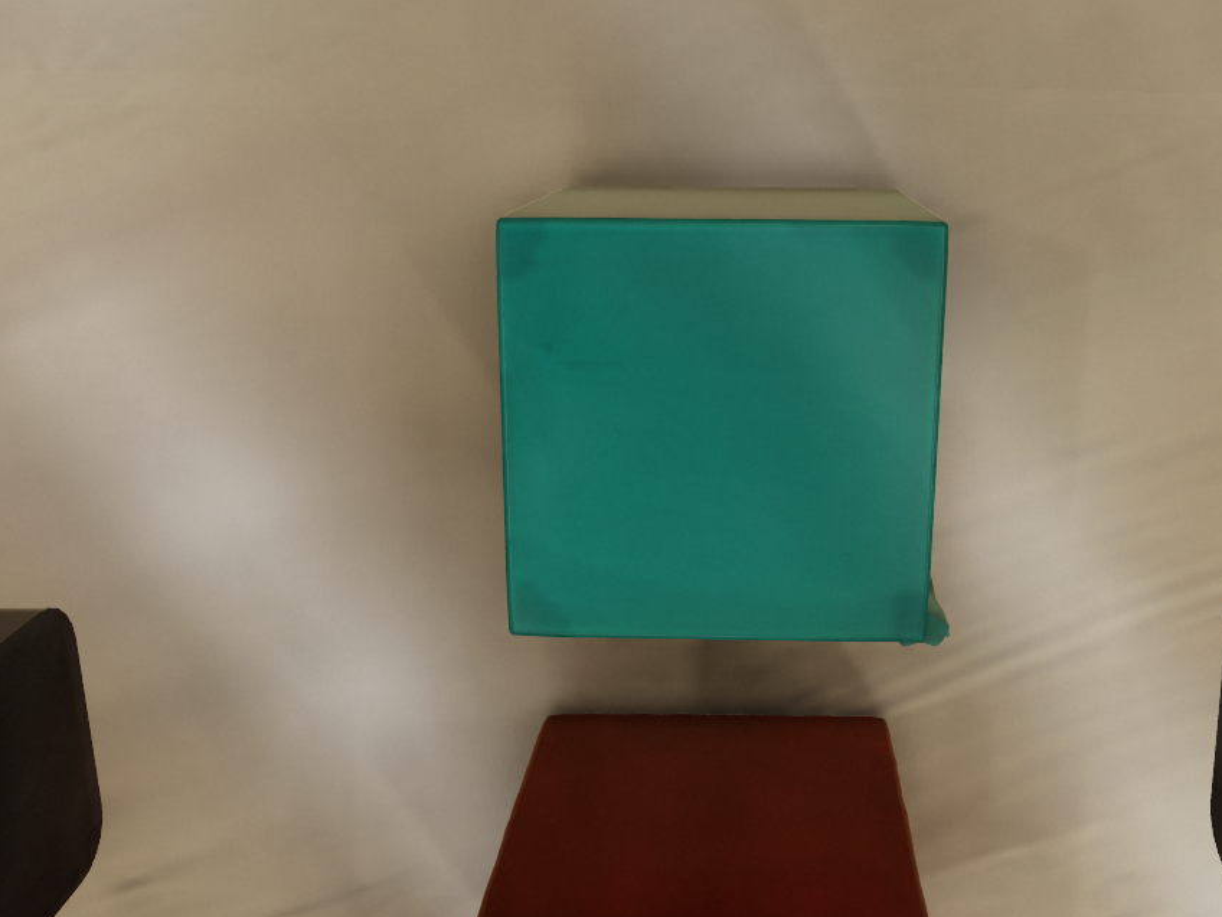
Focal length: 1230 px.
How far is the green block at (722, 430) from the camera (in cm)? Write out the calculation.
Actual size ~ 5.0 cm
Edge pixels: (722, 187), (722, 640)
Apparent size = 640 - 187 = 453 px
Distance from the camera = focal length * actual size / apparent size = 1230 * 5.0 / 453 = 13.6 cm
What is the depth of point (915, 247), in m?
0.119
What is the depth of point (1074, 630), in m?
0.176
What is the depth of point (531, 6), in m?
0.157
